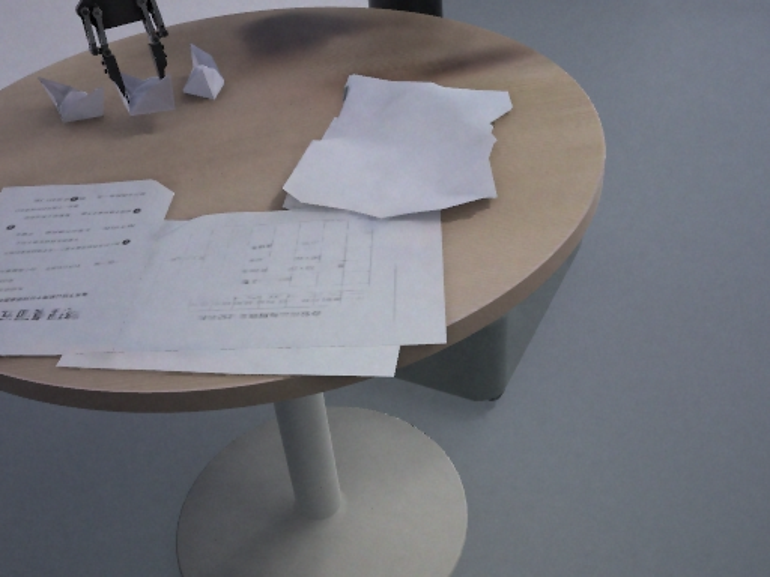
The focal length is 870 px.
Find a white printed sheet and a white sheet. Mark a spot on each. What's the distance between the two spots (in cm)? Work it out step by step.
White printed sheet: at (242, 299), depth ≈ 79.7 cm
White sheet: at (254, 358), depth ≈ 73.5 cm
Difference in the image plane ≈ 5.3 cm
Depth difference = 79.7 − 73.5 = 6.2 cm
Distance = √(difference in the image plane² + depth difference²) = √(5.3² + 6.2²) = 8.2 cm
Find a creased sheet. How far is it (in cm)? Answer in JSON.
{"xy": [441, 134], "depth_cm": 100.2}
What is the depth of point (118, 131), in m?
1.083
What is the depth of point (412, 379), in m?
1.649
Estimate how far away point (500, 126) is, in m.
1.016
